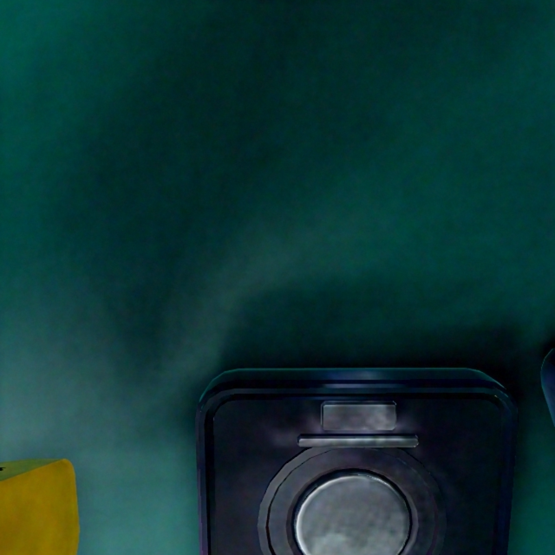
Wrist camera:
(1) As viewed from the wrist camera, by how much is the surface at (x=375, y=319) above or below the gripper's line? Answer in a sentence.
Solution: According to the wrist camera, the surface at (x=375, y=319) sits relative to the claw's center line at 2.2 cm up.
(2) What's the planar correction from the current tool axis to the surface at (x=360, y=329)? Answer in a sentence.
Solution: Aiming the tool tip at the surface at (x=360, y=329) without moving forward requires 0.8 cm right and 2.0 cm up.
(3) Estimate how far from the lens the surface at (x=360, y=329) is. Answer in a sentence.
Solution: The surface at (x=360, y=329) lies at roughly 7.7 cm from the camera.
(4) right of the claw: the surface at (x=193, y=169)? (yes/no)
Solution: no
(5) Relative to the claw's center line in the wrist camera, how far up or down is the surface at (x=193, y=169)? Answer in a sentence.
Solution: In the gripper's frame, the surface at (x=193, y=169) sits relative to its pointing line, up or down, at 4.5 cm up.
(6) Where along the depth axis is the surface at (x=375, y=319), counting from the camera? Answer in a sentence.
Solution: The surface at (x=375, y=319) appears at a camera distance of 7.7 cm.
